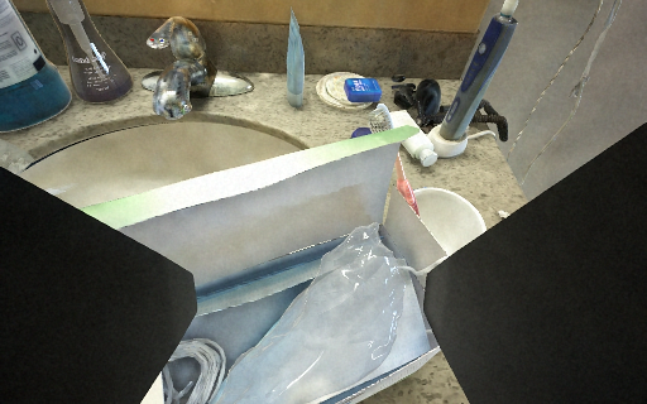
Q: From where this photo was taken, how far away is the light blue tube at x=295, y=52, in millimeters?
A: Maybe 437 millimeters.
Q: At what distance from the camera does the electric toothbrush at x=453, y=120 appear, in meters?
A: Estimated at 0.429 meters.
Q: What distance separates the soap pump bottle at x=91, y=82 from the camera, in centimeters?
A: It's roughly 45.5 centimeters from the lens.
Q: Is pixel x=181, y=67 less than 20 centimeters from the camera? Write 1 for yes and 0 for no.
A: 0
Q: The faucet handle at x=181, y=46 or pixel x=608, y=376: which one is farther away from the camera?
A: The faucet handle at x=181, y=46 lies farther out.
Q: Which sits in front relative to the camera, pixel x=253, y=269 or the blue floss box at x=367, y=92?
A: Pixel x=253, y=269 is nearer.
